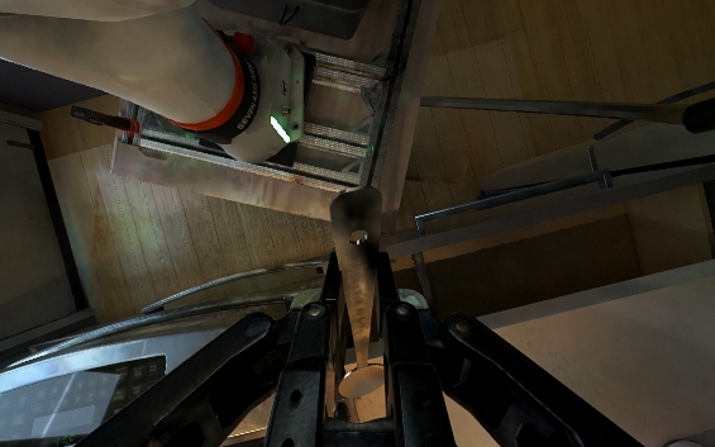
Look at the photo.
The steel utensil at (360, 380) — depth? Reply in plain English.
In camera coordinates, the steel utensil at (360, 380) has a depth of 27.4 cm.
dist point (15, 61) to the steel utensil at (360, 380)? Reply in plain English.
As the crow flies, point (15, 61) to the steel utensil at (360, 380) is 39.5 cm.
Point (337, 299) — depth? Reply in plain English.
The distance from the camera to point (337, 299) is 9.4 cm.
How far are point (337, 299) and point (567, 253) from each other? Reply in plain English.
Straight-line distance, point (337, 299) to point (567, 253): 61.9 cm.
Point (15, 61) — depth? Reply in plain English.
The camera is separated from point (15, 61) by 16.2 cm.
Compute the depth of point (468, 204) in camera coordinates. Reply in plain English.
Point (468, 204) has a depth from the camera of 39.4 cm.
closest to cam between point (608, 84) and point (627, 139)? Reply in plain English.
Out of point (608, 84) and point (627, 139), closest to the camera is point (627, 139).
